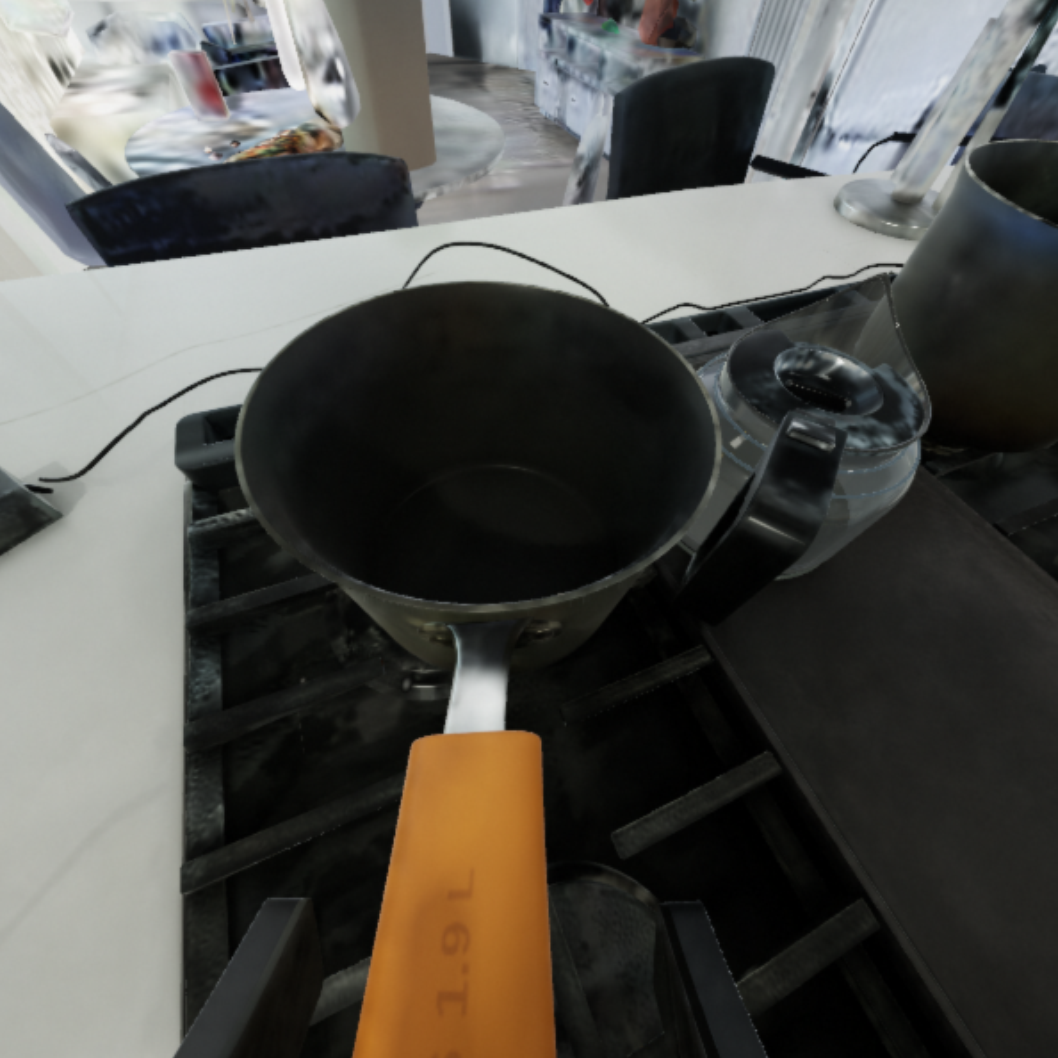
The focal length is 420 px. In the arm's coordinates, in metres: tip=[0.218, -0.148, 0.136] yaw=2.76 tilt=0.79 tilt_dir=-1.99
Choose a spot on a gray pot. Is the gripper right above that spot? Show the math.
Gray pot: at (561, 467)
Where the gripper would land: (504, 848)
Offset right in the picture ≈ 0.032 m
Offset up in the picture ≈ 0.203 m
Picture right, in the arm's axes = (cos(yaw), sin(yaw)) = (cos(2.76), sin(2.76)) = (-0.928, 0.372)
Picture up, in the arm's axes = (-sin(yaw), cos(yaw)) = (-0.372, -0.928)
Move = offset right × picture right + offset up × picture up = 0.032 × (-0.928, 0.372) + 0.203 × (-0.372, -0.928) = (-0.105, -0.176) m
New position = tip + move = (0.218, -0.148) + (-0.105, -0.176) = (0.113, -0.324) m
Length of the move = √((-0.105)² + (-0.176)²) = 0.205 m
Lined up (within 0.02 m)? 0.205 ≥ 0.02, so no
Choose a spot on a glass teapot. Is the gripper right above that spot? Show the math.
Glass teapot: at (838, 421)
Where the gripper would land: (504, 848)
Offset right in the picture ≈ 0.146 m
Offset up in the picture ≈ 0.163 m
Picture right, in the arm's axes = (cos(yaw), sin(yaw)) = (cos(2.76), sin(2.76)) = (-0.928, 0.372)
Picture up, in the arm's axes = (-sin(yaw), cos(yaw)) = (-0.372, -0.928)
Move = offset right × picture right + offset up × picture up = 0.146 × (-0.928, 0.372) + 0.163 × (-0.372, -0.928) = (-0.196, -0.097) m
New position = tip + move = (0.218, -0.148) + (-0.196, -0.097) = (0.022, -0.245) m
Length of the move = √((-0.196)² + (-0.097)²) = 0.219 m
Lined up (within 0.02 m)? 0.219 ≥ 0.02, so no
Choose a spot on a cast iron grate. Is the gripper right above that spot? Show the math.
Cast iron grate: at (805, 948)
Where the gripper would land: (504, 848)
Offset right in the picture ≈ 0.120 m
Offset up in the picture ≈ -0.031 m
Picture right, in the arm's axes = (cos(yaw), sin(yaw)) = (cos(2.76), sin(2.76)) = (-0.928, 0.372)
Picture up, in the arm's axes = (-sin(yaw), cos(yaw)) = (-0.372, -0.928)
Move = offset right × picture right + offset up × picture up = 0.120 × (-0.928, 0.372) + (-0.031) × (-0.372, -0.928) = (-0.100, 0.073) m
New position = tip + move = (0.218, -0.148) + (-0.100, 0.073) = (0.118, -0.075) m
Length of the move = √((-0.100)² + 0.073²) = 0.124 m
Lined up (within 0.02 m)? 0.124 ≥ 0.02, so no
